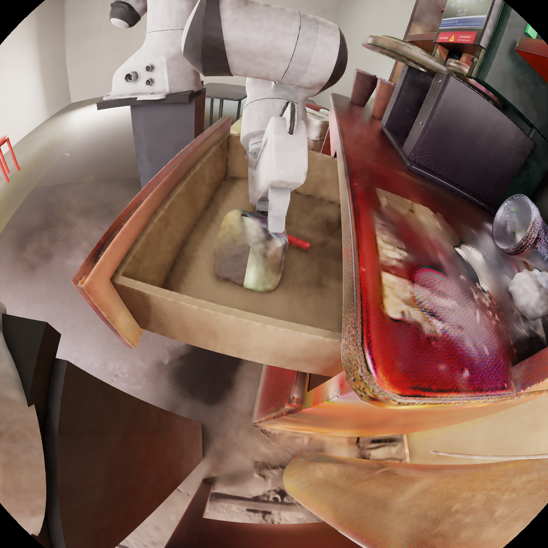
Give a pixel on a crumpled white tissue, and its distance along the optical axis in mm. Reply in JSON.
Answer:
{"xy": [527, 303], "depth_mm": 173}

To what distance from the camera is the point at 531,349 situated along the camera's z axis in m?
0.157

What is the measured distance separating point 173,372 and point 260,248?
29.10 inches

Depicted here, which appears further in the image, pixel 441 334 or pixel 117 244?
pixel 117 244

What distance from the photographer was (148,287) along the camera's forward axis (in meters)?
0.195

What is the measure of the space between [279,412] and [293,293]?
21.4 cm

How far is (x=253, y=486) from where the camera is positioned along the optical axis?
62.8 cm

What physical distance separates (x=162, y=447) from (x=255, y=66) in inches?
18.54

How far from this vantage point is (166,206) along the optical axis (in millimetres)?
258

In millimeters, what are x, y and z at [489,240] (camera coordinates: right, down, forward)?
(323, -50, 266)

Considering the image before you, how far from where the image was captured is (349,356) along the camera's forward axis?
0.143 meters

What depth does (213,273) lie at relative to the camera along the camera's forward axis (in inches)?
13.00

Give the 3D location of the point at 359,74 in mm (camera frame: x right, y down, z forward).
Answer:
(247, -574, 513)

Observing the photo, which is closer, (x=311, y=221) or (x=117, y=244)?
(x=117, y=244)

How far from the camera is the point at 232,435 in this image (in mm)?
733

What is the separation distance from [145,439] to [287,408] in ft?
0.636

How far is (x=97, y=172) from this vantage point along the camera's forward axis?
1.454 meters

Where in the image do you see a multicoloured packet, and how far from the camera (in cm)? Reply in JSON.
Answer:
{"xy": [235, 262], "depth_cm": 32.2}

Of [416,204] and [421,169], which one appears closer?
[416,204]
